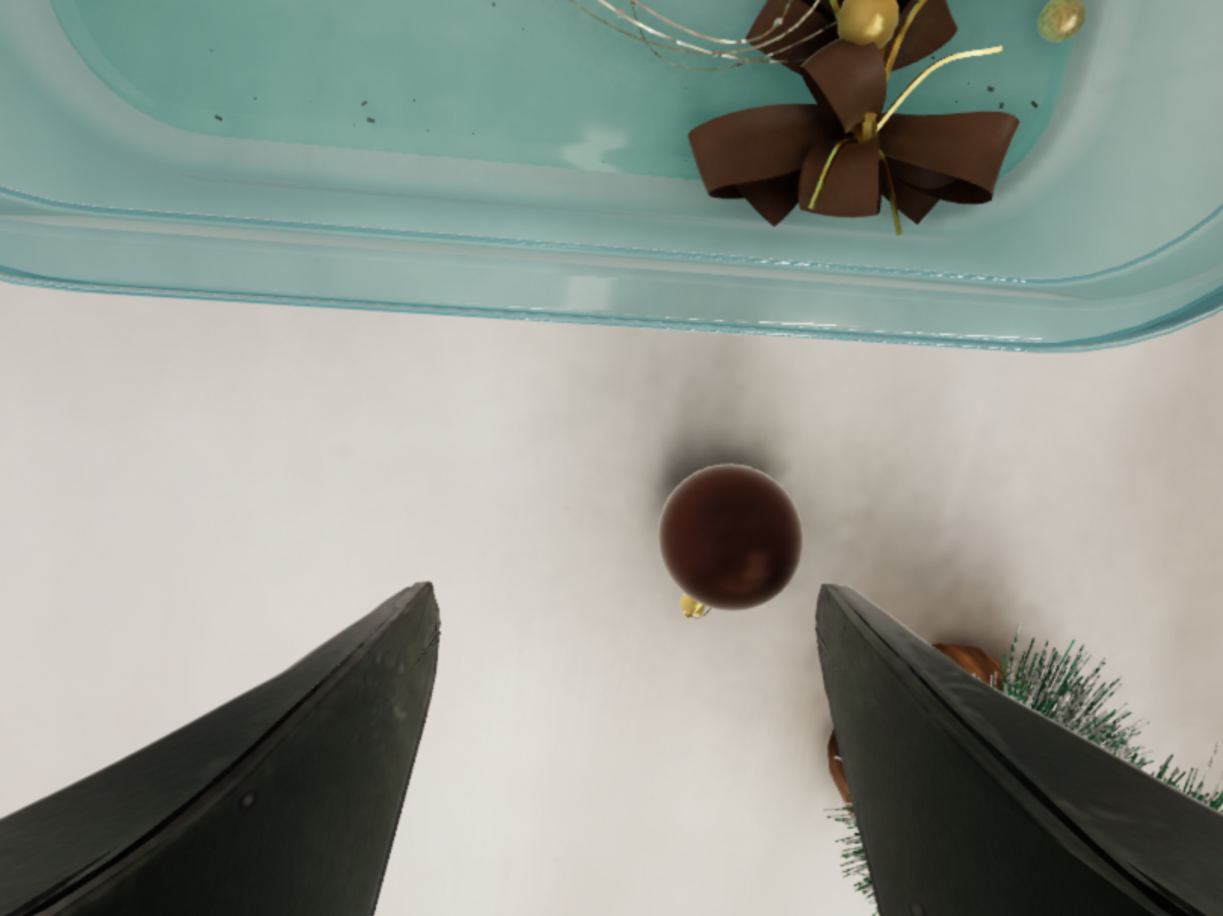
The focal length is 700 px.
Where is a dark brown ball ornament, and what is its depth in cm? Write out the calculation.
Pixel: (723, 533)
Edges: (707, 467), (754, 607)
Size in the image = √((754 - 707)² + (607 - 467)²) = 148 px
True size ≈ 4.7 cm
Depth = focal length × true size / size in the image = 700 × 4.7 / 148 = 22.2 cm
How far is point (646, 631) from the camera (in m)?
0.273
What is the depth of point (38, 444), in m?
0.228
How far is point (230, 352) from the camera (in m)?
0.226
